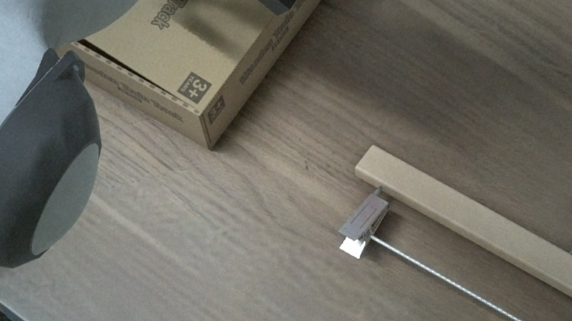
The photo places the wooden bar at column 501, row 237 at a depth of one hundred ninety-two centimetres.
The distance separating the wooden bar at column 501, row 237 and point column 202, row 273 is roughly twenty-three centimetres.
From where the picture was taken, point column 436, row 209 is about one hundred ninety-four centimetres away.
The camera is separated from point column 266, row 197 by one hundred ninety-eight centimetres.
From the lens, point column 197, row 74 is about one hundred ninety-six centimetres away.
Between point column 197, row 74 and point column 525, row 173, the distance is twenty-six centimetres.
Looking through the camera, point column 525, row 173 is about one hundred ninety-six centimetres away.
